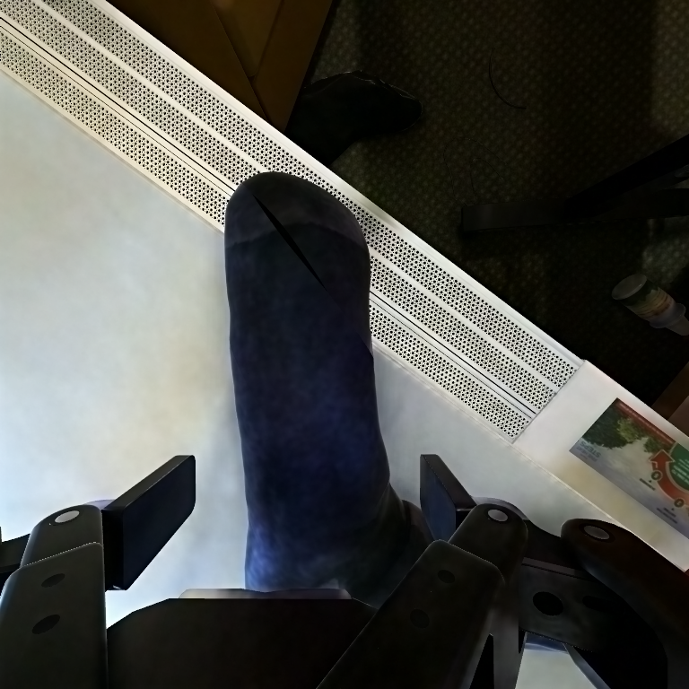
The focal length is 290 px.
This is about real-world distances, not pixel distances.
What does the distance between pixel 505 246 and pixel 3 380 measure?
1.04m

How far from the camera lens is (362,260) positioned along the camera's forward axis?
0.13 metres

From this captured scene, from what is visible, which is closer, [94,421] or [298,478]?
[298,478]

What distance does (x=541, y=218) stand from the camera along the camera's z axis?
31.18 inches

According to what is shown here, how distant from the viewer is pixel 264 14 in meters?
0.51

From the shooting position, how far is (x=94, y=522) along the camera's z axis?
0.211 feet

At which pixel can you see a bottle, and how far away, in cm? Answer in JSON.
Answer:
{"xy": [662, 311], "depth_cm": 80.6}

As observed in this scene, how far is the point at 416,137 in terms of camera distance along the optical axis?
855 millimetres

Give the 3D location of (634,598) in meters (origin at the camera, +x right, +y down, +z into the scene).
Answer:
(0.048, 0.042, 0.048)

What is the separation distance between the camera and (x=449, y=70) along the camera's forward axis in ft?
2.73

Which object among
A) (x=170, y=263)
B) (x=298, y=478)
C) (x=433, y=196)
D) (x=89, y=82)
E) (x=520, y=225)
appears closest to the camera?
(x=298, y=478)

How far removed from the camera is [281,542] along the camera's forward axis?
110 millimetres

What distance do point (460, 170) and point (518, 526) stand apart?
102.0 cm

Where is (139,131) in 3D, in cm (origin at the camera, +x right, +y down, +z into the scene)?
(-21.2, -22.1, 29.9)

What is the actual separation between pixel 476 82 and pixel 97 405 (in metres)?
1.16

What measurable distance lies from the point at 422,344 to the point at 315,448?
0.24m

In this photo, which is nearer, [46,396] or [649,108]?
[46,396]

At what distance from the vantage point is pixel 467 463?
149 mm
